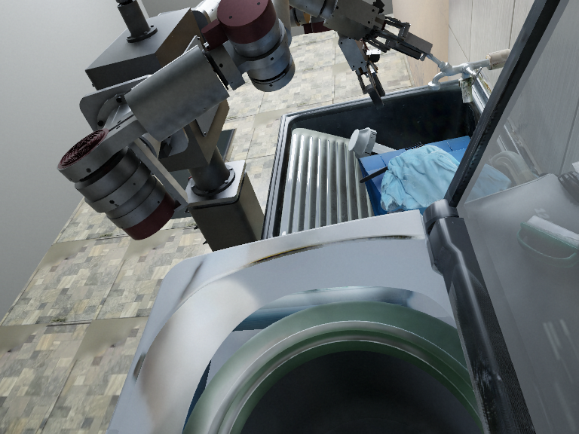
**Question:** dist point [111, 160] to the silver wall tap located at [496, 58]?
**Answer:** 29.5 in

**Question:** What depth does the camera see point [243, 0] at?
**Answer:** 20.5 in

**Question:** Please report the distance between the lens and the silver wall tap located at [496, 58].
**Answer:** 31.9 in

